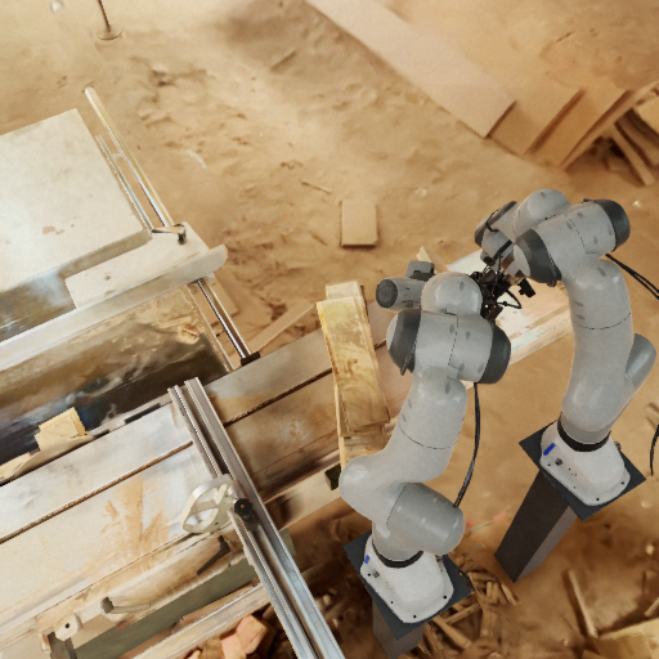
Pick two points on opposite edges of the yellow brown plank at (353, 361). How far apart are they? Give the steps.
Actual size ≈ 9.9 cm
Endpoints: (332, 367), (370, 358)
Size in the image = √((370 - 332)² + (367 - 358)²) = 39 px
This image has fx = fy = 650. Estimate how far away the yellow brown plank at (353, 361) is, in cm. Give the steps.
Depth = focal length × actual size / size in the image = 650 × 9.9 / 39 = 165.0 cm
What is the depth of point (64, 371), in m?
1.86
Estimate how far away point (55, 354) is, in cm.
190.0
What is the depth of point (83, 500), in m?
1.66
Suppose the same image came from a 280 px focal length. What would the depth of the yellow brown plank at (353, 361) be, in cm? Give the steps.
Depth = focal length × actual size / size in the image = 280 × 9.9 / 39 = 71.1 cm
